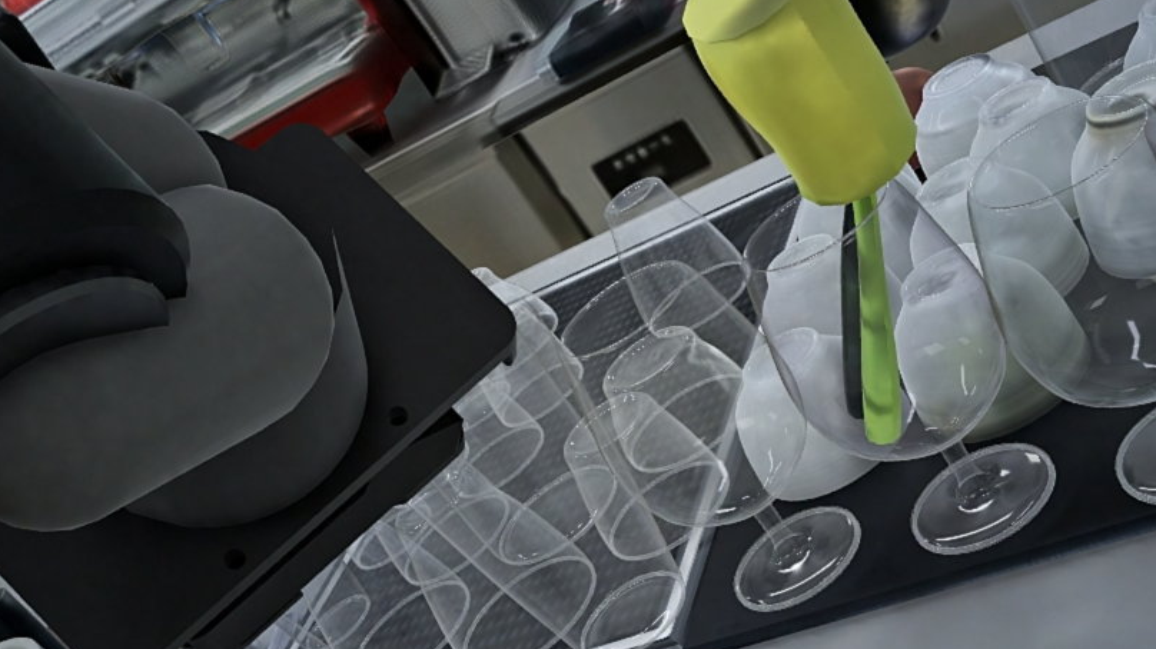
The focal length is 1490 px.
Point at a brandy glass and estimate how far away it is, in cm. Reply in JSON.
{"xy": [651, 348], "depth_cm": 54.3}
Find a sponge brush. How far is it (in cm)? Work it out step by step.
Pixel: (863, 130)
Edge pixels: (746, 120), (869, 36)
Apparent size = √((869 − 746)² + (120 − 36)²) = 149 px
Actual size ≈ 4.6 cm
Depth = focal length × actual size ÷ apparent size = 1490 × 4.6 ÷ 149 = 46.0 cm
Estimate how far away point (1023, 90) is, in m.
0.742
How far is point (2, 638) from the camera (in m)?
0.746
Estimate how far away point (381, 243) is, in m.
0.294
